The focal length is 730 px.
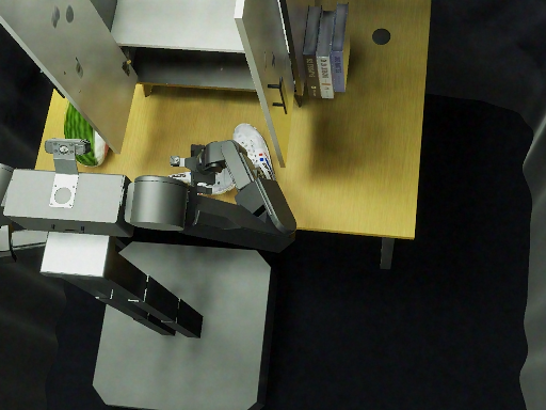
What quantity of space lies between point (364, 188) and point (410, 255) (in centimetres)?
76.1

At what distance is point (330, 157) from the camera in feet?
7.37

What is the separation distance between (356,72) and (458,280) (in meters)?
0.98

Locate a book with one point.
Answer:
(342, 21)

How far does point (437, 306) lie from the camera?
2.79m

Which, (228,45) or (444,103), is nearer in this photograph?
(228,45)

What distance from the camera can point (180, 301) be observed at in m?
2.33

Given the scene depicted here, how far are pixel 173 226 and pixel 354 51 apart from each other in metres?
1.05

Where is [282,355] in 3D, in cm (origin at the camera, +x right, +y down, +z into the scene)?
(3.5, 58.0, 281.0)

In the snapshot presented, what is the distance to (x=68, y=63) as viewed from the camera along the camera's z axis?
5.863 feet

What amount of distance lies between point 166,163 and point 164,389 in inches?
32.81

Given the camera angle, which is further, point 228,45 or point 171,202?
point 228,45

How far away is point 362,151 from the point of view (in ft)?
7.35

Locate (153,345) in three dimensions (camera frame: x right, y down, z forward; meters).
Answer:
(-0.436, 0.510, 2.637)

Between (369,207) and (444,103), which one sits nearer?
(369,207)

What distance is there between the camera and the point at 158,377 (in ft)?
8.52

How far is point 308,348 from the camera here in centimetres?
280.6

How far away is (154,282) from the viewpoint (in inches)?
80.48
